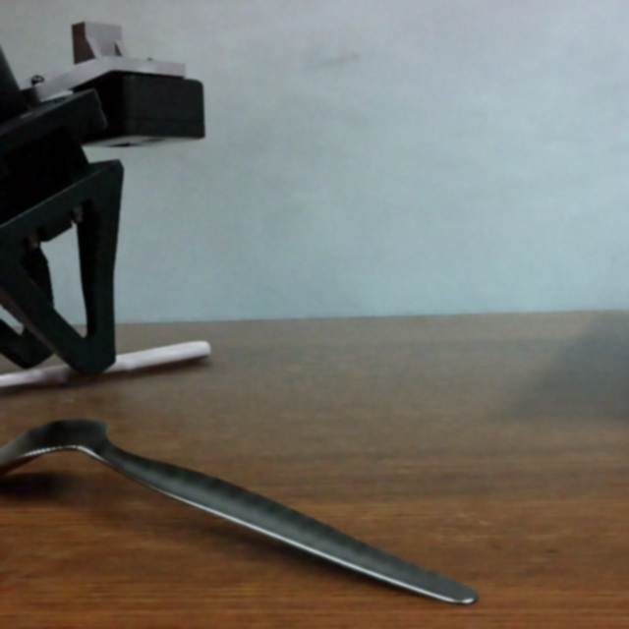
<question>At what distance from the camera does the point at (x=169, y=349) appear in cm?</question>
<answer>41 cm</answer>
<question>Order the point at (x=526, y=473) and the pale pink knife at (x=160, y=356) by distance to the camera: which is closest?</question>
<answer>The point at (x=526, y=473)</answer>
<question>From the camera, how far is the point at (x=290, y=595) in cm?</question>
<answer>15 cm</answer>
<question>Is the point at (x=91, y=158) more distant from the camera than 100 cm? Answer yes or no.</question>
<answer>No</answer>
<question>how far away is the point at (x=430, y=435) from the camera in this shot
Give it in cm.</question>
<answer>26 cm</answer>
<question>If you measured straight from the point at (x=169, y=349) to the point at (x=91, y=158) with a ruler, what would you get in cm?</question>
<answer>26 cm</answer>
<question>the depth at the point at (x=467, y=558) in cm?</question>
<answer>16 cm</answer>
